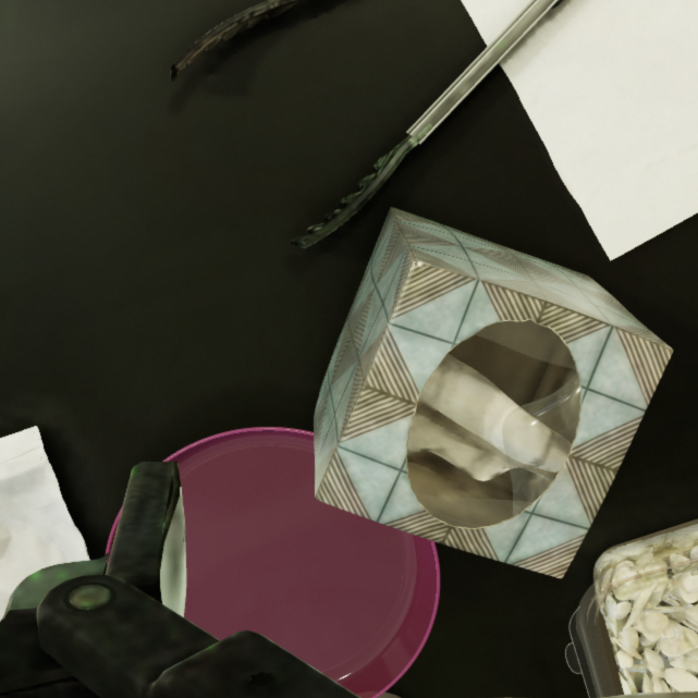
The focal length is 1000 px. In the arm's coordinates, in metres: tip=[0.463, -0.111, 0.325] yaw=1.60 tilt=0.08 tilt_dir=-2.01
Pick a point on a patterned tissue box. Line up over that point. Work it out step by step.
Patterned tissue box: at (451, 298)
Going straight down, the gripper lands at: (353, 206)
Offset right in the image ≈ 0.034 m
Offset up in the image ≈ -0.023 m
Image right, in the arm's axes = (cos(yaw), sin(yaw)) = (cos(1.60), sin(1.60)) = (-0.029, 1.000)
Image up, in the arm's axes = (-sin(yaw), cos(yaw)) = (-1.000, -0.029)
Move = offset right * image right + offset up * image up = 0.034 * (-0.029, 1.000) + (-0.023) * (-1.000, -0.029) = (0.022, 0.035) m
Target = tip + move = (0.463, -0.111) + (0.022, 0.035) = (0.485, -0.076) m
Distance to move = sqrt(0.022^2 + 0.035^2) = 0.041 m
Lined up before moving (within 0.02 m)? 0.041 >= 0.02, so no
